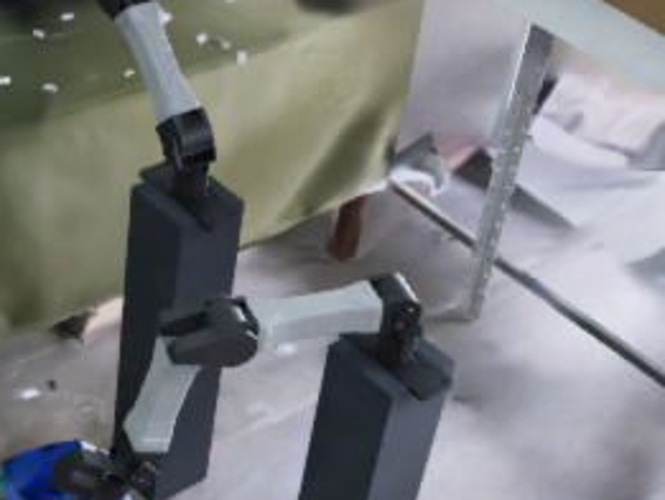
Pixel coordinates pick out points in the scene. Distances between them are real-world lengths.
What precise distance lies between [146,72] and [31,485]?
74.2cm

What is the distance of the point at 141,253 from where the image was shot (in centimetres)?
245.9

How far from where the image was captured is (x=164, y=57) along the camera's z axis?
2.342 meters

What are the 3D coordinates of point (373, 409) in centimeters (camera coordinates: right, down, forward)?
(6.2, 24.3, 212.3)

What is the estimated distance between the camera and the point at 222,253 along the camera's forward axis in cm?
246.0

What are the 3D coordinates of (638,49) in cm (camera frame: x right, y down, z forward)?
(59.8, -39.1, 282.6)

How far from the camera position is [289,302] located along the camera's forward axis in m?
2.011

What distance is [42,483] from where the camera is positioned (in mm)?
2410

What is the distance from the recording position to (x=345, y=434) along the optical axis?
7.206ft

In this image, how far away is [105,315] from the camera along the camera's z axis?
315.9 cm

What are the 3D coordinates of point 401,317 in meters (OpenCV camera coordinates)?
(0.100, 0.100, 2.055)

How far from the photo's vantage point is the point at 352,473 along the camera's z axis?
221.5cm

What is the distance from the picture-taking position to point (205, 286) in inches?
97.41
